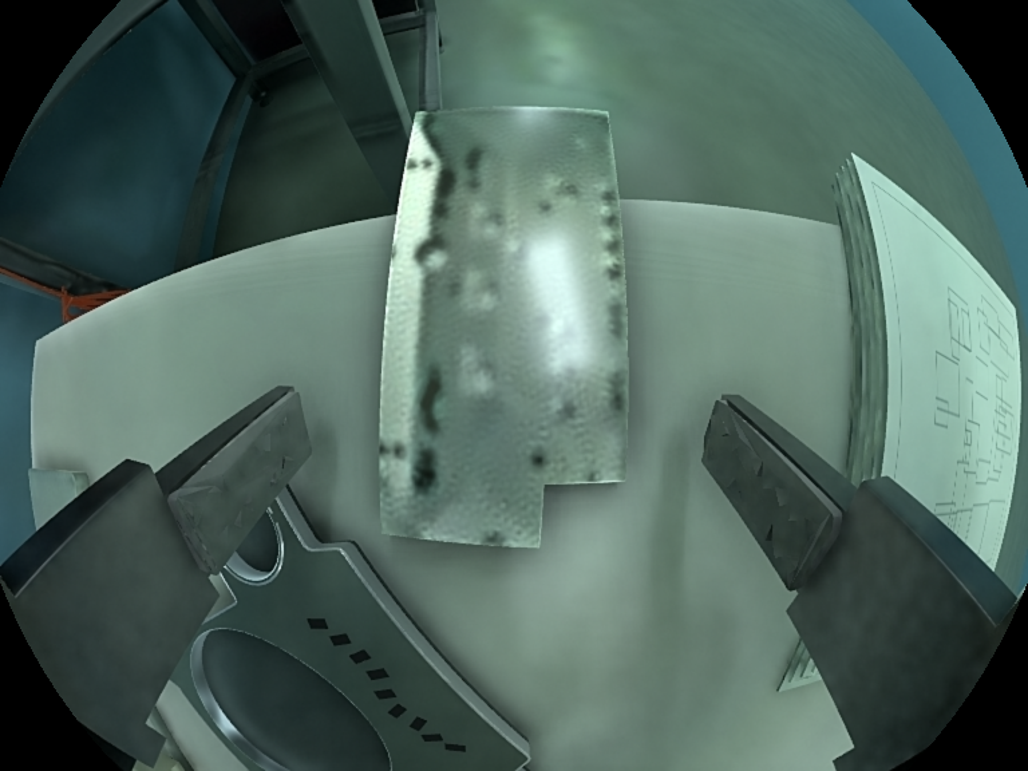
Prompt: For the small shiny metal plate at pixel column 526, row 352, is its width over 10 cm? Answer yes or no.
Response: no

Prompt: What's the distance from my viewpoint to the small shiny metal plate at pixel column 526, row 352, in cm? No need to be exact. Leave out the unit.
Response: 9

